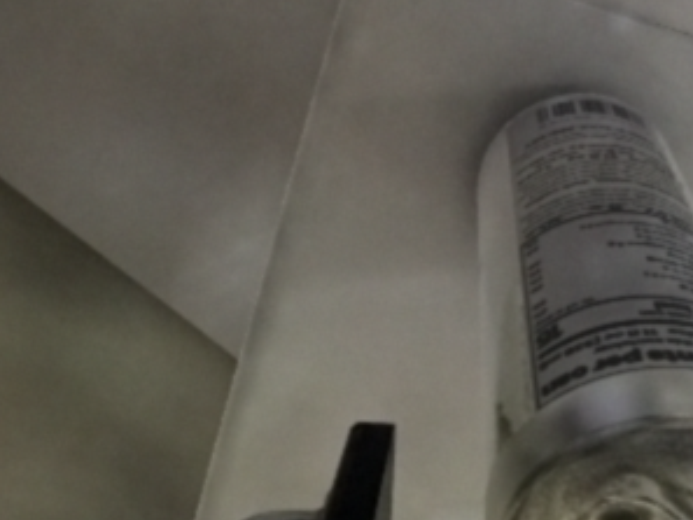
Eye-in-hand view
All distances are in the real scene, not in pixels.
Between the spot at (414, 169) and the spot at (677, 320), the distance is 6 inches.
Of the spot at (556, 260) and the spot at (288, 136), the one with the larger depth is the spot at (288, 136).
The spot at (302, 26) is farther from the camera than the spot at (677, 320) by 17 inches.
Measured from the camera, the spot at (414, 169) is 11 inches away.
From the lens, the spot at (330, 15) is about 23 inches away.
